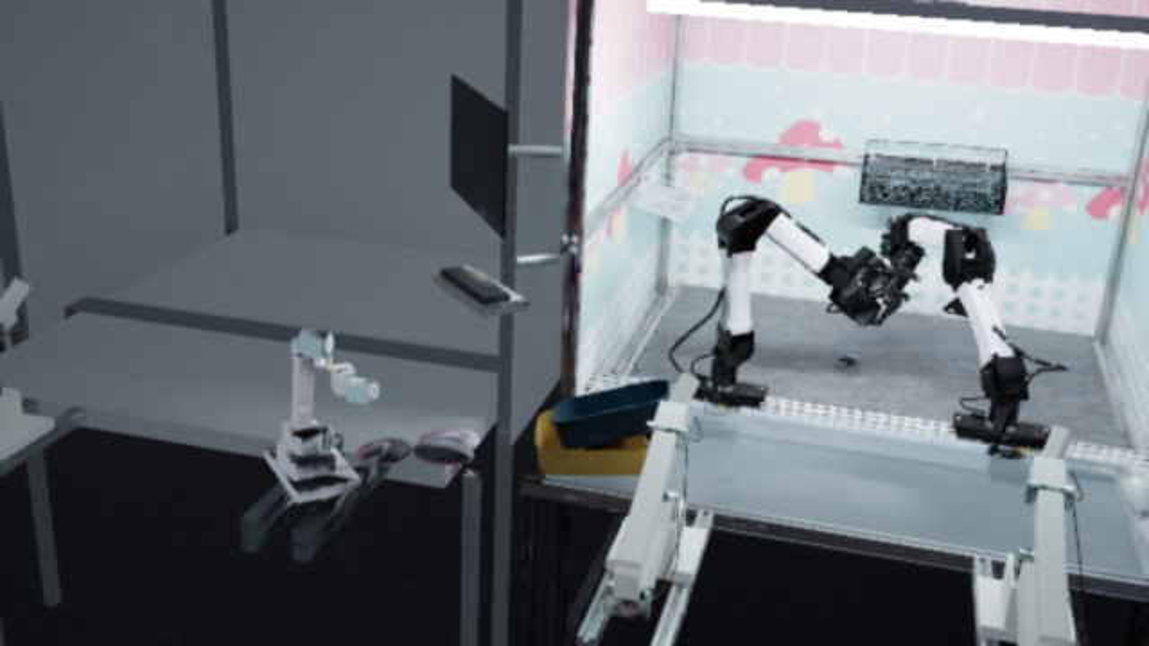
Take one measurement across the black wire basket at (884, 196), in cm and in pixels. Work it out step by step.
Real size: about 35.6 cm
Edge pixels: (862, 175), (1006, 188)
Size in pixels = sqrt((1006 - 862)^2 + (188 - 175)^2) = 145 px
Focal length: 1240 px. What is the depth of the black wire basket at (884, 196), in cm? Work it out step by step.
Distance = focal length * real size / size in pixels = 1240 * 35.6 / 145 = 304.4 cm
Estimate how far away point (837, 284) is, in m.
2.761
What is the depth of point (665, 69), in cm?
332.0
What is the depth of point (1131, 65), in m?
3.101
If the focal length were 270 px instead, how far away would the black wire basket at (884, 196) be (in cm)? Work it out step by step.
Distance = focal length * real size / size in pixels = 270 * 35.6 / 145 = 66.3 cm
